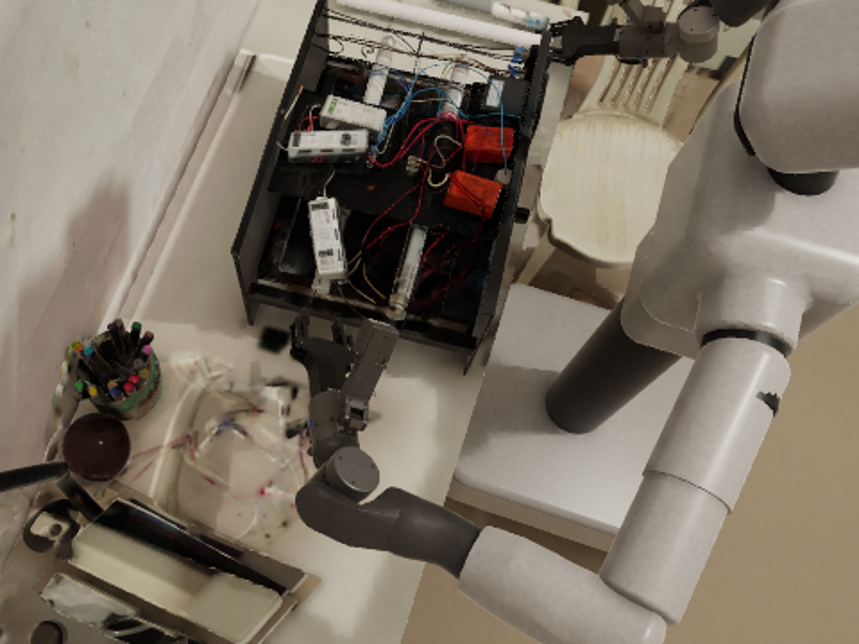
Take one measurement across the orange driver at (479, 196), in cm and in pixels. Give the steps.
Actual span ≈ 6.7 cm
Edge pixels: (449, 187), (497, 202)
Span in the image = √((497 − 449)² + (202 − 187)²) = 50 px
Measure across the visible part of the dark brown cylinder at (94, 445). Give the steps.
Actual span ≈ 10.1 cm
Edge pixels: (71, 422), (121, 472)
Span in the image = √((121 − 71)² + (472 − 422)²) = 71 px
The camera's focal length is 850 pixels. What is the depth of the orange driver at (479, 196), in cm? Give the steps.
Distance from the camera = focal length × actual span ÷ span in the image = 850 × 6.7 ÷ 50 = 113.9 cm
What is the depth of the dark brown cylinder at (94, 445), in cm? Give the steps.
Distance from the camera = focal length × actual span ÷ span in the image = 850 × 10.1 ÷ 71 = 120.9 cm
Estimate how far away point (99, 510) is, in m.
1.16
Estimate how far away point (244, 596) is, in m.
1.08
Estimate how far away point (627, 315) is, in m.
1.20
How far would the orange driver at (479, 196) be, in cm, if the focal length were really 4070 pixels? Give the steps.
Distance from the camera = focal length × actual span ÷ span in the image = 4070 × 6.7 ÷ 50 = 545.4 cm
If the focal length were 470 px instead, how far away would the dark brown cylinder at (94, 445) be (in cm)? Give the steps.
Distance from the camera = focal length × actual span ÷ span in the image = 470 × 10.1 ÷ 71 = 66.9 cm
